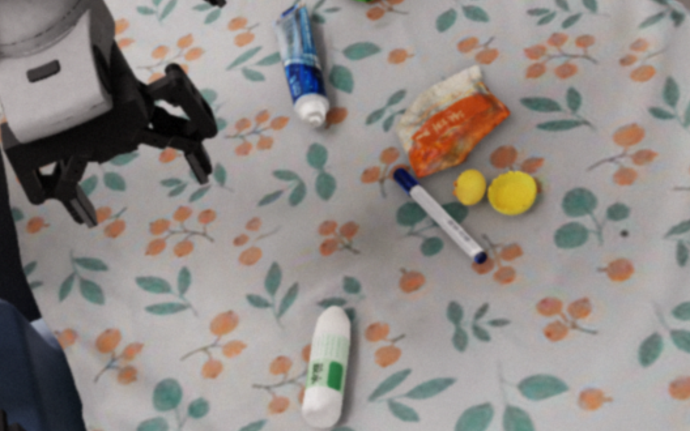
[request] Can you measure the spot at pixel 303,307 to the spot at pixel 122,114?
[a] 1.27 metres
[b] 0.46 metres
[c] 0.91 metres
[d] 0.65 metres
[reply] [b] 0.46 metres
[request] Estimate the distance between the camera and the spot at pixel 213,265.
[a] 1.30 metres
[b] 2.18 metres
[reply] [a] 1.30 metres
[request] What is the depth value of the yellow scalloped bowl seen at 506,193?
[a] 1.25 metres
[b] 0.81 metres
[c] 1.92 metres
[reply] [a] 1.25 metres
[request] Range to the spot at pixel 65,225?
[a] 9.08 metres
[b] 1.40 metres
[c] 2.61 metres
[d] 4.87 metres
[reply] [b] 1.40 metres
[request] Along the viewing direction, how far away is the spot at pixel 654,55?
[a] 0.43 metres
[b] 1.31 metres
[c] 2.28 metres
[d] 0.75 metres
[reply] [b] 1.31 metres
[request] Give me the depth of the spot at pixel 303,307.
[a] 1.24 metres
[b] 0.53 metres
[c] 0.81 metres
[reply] [a] 1.24 metres
